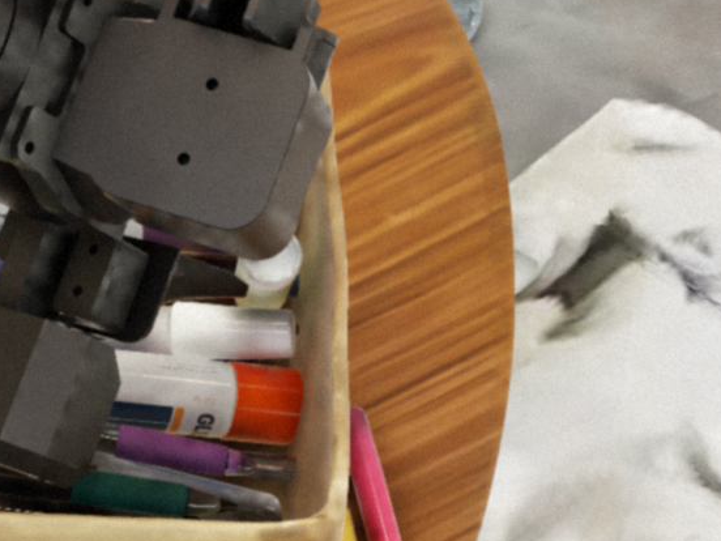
- Of the spot at pixel (537, 148) and the pen at (129, 442), which sits deeper in the scene?
- the spot at pixel (537, 148)
- The spot at pixel (342, 149) vs the pink stick at (382, 505): is the first one farther from the camera? True or false?
- true
- Compare the depth of the spot at pixel (508, 154) and the spot at pixel (461, 80); which is closer to the camera?
- the spot at pixel (461, 80)
- Depth to the spot at pixel (643, 528), please.
- 117 cm
- Tell me the distance from the camera to the spot at pixel (550, 362).
- 125 cm
